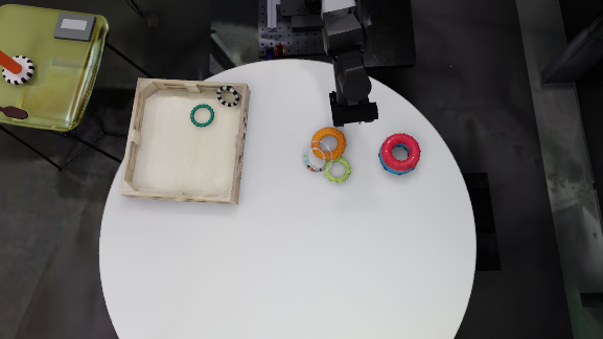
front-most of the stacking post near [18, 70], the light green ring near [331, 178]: The light green ring
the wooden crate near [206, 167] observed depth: 119 centimeters
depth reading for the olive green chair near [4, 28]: 168 centimeters
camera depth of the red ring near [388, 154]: 111 centimeters
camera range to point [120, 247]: 116 centimeters
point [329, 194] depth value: 116 centimeters
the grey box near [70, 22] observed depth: 165 centimeters
